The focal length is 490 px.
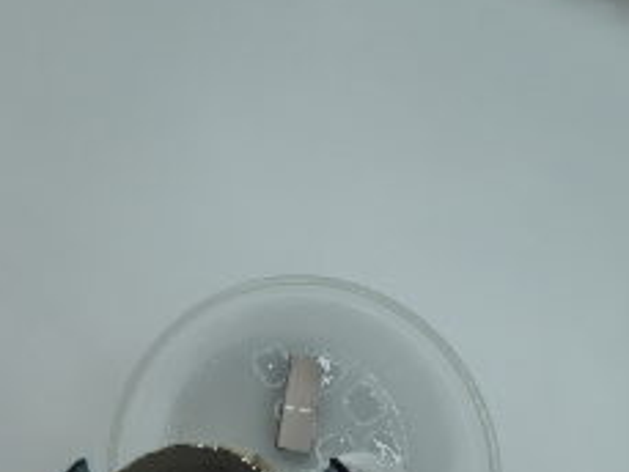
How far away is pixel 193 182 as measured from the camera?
1.008ft

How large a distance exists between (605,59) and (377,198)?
185mm

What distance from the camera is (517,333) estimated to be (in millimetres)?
293

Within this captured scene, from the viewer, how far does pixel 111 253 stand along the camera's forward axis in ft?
0.92

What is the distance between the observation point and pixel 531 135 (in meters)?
0.35

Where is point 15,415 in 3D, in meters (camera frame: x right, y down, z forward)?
(-0.166, 0.099, 0.231)

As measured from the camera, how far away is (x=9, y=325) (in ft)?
0.83

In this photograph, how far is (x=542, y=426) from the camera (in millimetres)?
271

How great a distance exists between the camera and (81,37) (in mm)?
343

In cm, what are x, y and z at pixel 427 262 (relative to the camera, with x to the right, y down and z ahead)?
(6.2, 2.1, 30.5)

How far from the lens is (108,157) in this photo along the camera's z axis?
12.08 inches

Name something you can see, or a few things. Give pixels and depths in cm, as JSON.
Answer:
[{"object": "grey-brown block", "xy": [298, 385], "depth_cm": 24.8}]

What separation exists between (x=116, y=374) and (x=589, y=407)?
26.3cm
